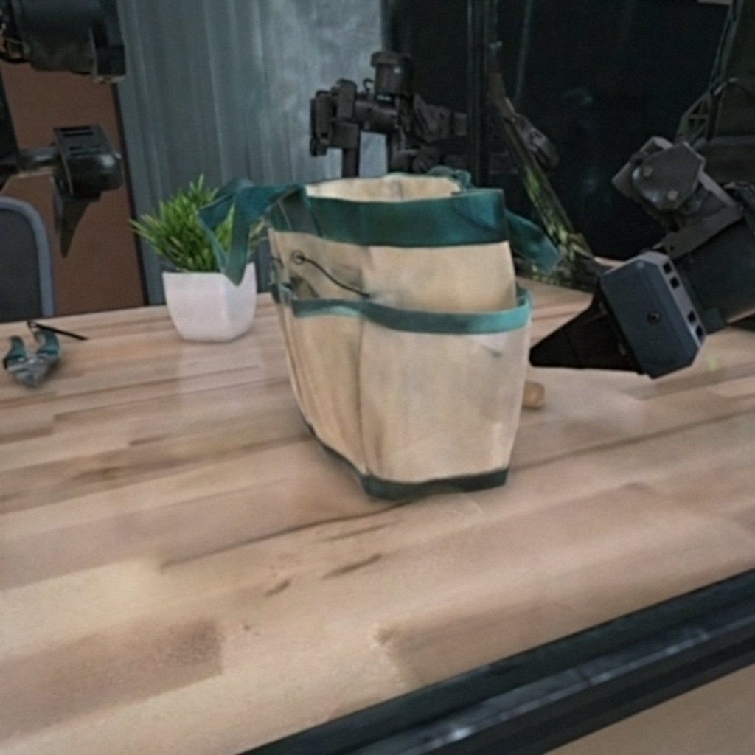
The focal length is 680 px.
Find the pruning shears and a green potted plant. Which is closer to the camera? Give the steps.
Pruning shears: at (40, 366), depth ≈ 55.6 cm
Green potted plant: at (222, 310), depth ≈ 62.7 cm
Compare the depths: 55.6 < 62.7
Closer: pruning shears
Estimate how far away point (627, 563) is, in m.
0.274
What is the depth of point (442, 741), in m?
0.172
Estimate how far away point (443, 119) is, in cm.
114.0
